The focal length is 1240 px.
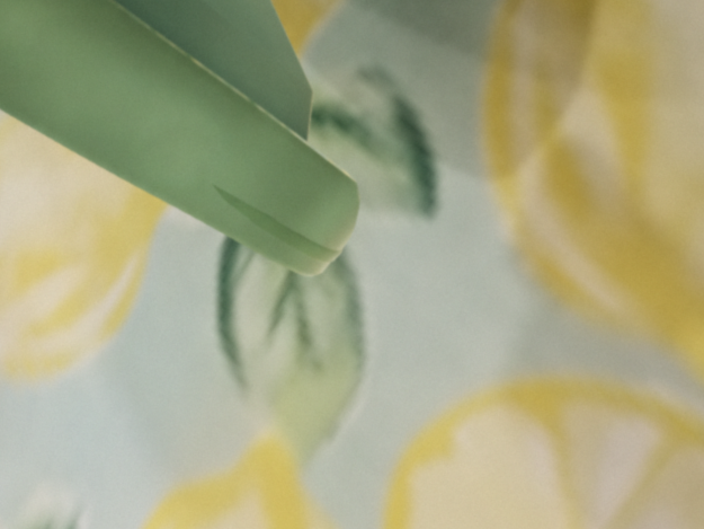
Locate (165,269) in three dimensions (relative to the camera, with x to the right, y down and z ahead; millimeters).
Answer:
(-41, 1, 271)

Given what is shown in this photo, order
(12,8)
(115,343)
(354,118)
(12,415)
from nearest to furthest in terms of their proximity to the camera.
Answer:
1. (12,8)
2. (354,118)
3. (115,343)
4. (12,415)

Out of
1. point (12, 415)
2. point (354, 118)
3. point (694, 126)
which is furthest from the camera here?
point (12, 415)

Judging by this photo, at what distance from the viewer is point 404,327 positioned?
0.229 metres

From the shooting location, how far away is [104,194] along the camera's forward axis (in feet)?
0.937

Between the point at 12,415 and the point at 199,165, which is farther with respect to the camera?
the point at 12,415

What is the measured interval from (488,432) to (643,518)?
0.101ft

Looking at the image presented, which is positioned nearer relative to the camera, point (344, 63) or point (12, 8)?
point (12, 8)

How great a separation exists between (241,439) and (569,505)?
75 millimetres

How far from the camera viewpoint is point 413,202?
0.230 meters

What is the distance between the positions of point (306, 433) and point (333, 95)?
67 mm

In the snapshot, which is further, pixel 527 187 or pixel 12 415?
pixel 12 415

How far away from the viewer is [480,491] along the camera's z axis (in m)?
0.217

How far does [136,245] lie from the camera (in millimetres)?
278

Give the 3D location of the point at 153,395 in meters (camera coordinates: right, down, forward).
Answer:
(-0.044, 0.029, 0.271)

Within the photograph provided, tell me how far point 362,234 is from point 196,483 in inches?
2.62

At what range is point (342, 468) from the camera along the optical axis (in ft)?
0.776

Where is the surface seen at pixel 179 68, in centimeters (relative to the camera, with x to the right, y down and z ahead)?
(-1.7, -1.9, 12.0)

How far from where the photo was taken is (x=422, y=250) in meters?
0.228

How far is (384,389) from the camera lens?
231mm

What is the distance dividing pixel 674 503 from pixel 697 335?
26 millimetres

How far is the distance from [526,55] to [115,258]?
0.112 metres

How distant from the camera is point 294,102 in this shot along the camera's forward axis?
5.65 inches
